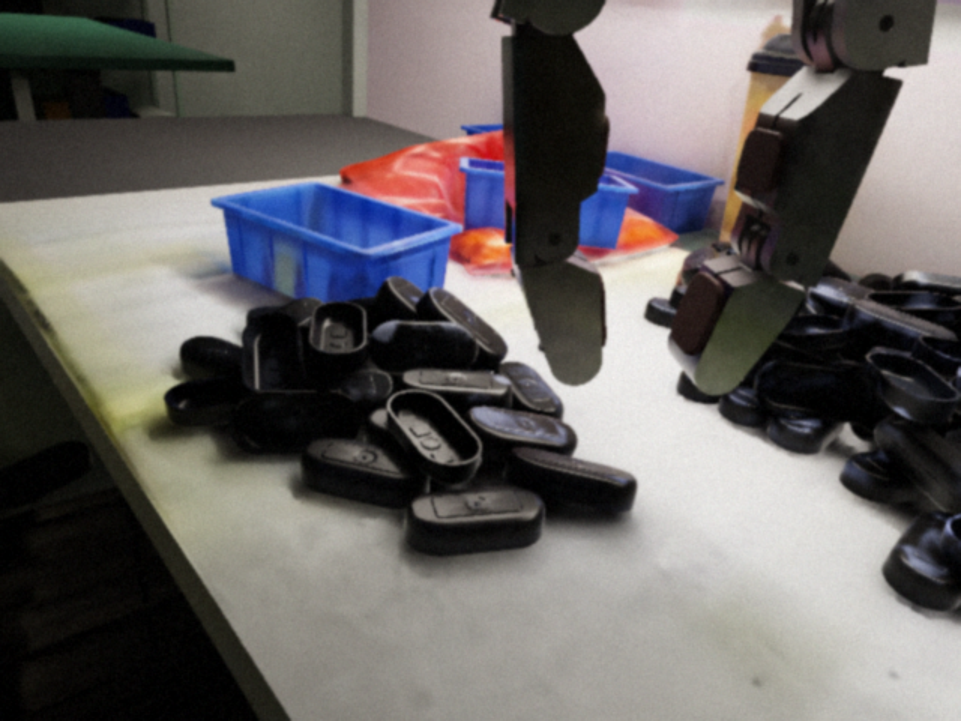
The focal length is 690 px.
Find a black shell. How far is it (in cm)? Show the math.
Position in the image: (532, 466)
Edges: (506, 464), (636, 494)
Size in pixels = sqrt((636 - 506)**2 + (494 - 464)**2) = 133 px
Actual size ~ 5.6 cm
Depth = focal length * actual size / size in pixels = 690 * 5.6 / 133 = 29.1 cm
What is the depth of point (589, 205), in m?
0.584
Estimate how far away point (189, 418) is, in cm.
31.7
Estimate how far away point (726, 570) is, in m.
0.272
